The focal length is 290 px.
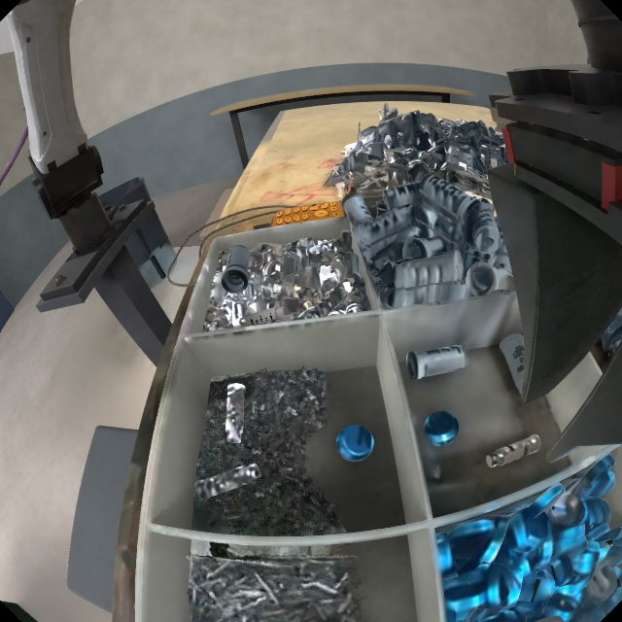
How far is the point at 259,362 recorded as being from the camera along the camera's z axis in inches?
5.48

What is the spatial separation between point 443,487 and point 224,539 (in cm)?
8.8

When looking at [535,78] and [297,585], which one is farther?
[297,585]

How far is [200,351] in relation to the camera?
131mm

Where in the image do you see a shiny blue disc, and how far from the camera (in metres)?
(436, 433), 0.111 metres

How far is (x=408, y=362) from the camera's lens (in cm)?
14.0

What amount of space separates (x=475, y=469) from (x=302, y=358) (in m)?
0.096

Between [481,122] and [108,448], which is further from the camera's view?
[108,448]

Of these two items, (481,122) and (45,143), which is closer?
(45,143)

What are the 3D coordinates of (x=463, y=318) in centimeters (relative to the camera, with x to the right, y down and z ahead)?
(7.1, 0.3, 12.4)

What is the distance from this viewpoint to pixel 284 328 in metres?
0.122

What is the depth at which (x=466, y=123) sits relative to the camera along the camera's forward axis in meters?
0.280

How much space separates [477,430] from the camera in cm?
11.2

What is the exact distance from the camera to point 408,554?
81 mm

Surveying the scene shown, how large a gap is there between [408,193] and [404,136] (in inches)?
9.20

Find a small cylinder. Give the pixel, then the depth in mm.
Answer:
(529, 444), 94 mm

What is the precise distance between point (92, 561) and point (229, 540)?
1.698 feet

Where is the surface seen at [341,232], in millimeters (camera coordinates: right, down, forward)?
(19, -49, 178)

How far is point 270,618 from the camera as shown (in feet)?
0.210
